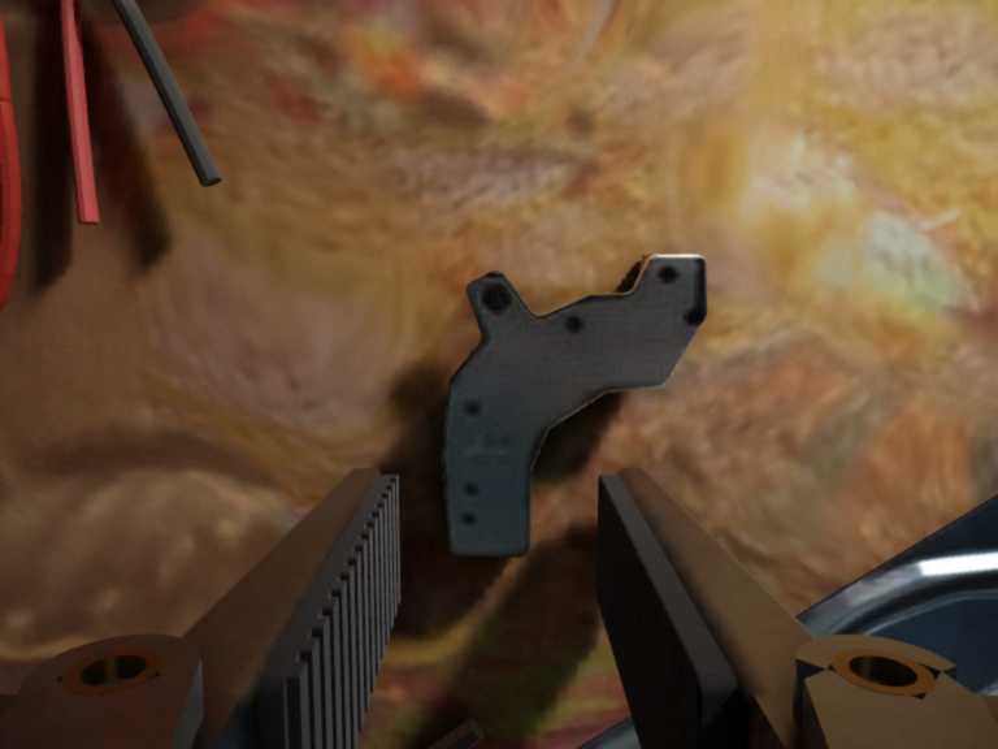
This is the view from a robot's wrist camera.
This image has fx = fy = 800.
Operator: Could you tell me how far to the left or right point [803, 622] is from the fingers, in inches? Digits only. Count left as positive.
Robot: -2.0
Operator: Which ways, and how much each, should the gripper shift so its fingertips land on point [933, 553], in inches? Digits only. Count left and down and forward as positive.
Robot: [-2.8, +0.2, +0.2]
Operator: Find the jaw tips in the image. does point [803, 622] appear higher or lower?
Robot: lower
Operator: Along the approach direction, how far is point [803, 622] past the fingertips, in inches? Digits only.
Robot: 0.2
